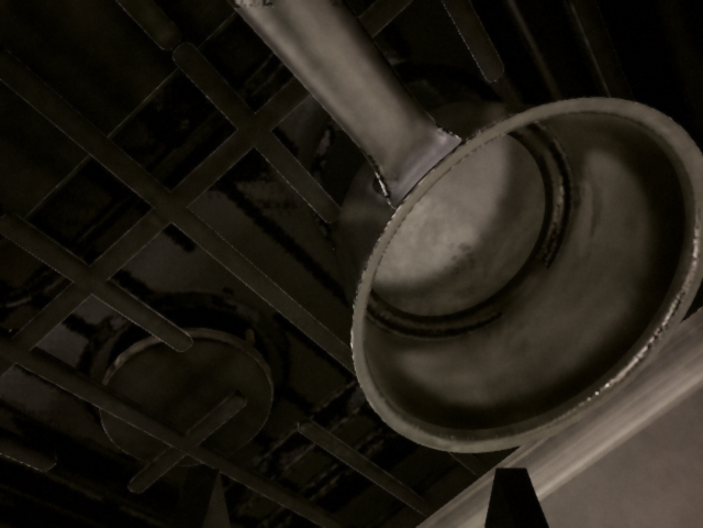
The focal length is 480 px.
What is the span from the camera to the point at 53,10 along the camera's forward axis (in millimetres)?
195

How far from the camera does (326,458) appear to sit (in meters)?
0.374

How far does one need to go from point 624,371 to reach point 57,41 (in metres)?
0.288

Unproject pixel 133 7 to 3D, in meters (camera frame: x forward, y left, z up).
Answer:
(0.176, 0.080, 0.094)

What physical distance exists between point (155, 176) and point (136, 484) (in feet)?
0.580

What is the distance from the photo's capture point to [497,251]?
266mm

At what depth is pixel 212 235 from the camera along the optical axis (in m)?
0.223

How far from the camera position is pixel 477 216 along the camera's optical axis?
0.827 ft

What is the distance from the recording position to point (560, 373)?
0.789ft

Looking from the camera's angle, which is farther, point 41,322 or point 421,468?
point 421,468

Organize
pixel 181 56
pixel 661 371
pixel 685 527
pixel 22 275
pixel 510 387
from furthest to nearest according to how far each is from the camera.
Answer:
pixel 661 371 > pixel 685 527 > pixel 22 275 > pixel 510 387 > pixel 181 56

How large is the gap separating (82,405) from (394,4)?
0.305m

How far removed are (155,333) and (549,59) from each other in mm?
261

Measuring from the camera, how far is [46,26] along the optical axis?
19.7cm

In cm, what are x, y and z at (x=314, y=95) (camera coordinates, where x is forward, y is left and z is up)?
(12.7, 1.0, 4.5)

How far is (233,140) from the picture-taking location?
0.678ft

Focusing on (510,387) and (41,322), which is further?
(510,387)

